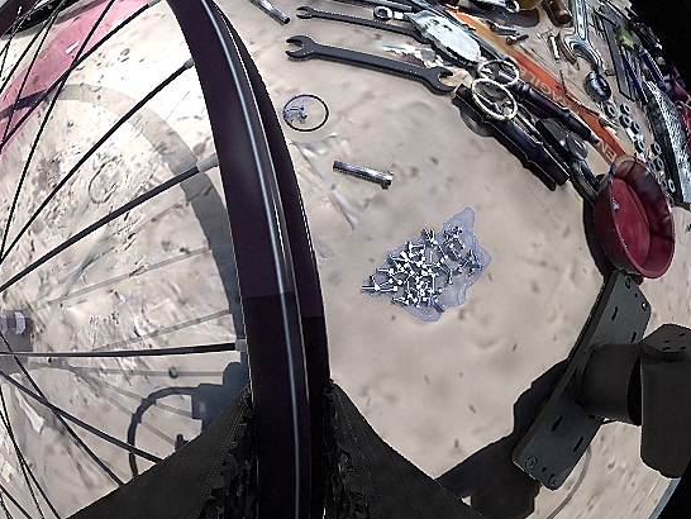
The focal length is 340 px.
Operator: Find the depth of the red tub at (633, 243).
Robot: 279 millimeters
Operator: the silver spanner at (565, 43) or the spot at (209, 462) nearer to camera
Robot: the spot at (209, 462)
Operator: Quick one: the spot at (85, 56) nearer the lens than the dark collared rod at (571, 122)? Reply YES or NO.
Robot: YES
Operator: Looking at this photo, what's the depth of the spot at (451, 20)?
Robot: 289 millimeters
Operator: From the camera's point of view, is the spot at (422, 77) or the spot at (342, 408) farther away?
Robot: the spot at (422, 77)
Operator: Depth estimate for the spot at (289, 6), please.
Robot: 288 millimeters
